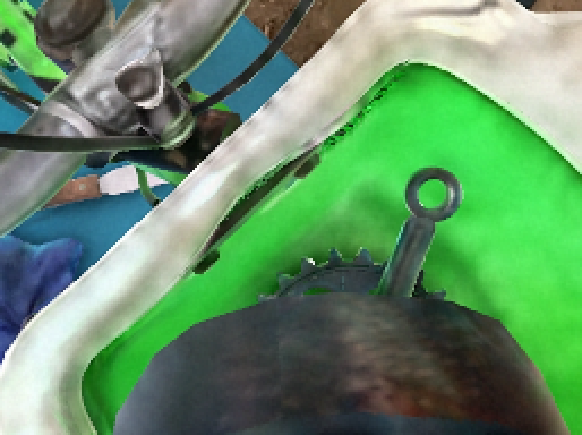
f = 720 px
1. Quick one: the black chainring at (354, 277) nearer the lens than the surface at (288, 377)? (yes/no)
No
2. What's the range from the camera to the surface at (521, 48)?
Approximately 8.0 in
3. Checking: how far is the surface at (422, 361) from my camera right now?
Approximately 3.0 in
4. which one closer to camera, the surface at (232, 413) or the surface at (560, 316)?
The surface at (232, 413)
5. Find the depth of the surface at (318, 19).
Approximately 49.2 in
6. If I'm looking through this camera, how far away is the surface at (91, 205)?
Approximately 21.3 in
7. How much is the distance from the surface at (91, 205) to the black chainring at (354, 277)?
Approximately 12.0 in
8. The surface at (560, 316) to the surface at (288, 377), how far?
Approximately 9.0 in
